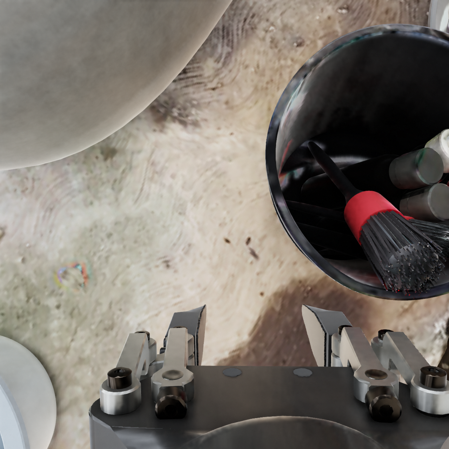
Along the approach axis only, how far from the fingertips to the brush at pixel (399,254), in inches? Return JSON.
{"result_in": 1.4}
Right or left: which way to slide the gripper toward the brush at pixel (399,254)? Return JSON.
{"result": "right"}
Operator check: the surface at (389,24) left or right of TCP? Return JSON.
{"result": "right"}
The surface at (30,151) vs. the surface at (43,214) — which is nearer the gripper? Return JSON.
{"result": "surface at (30,151)"}
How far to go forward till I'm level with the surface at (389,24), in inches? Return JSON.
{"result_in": 3.0}
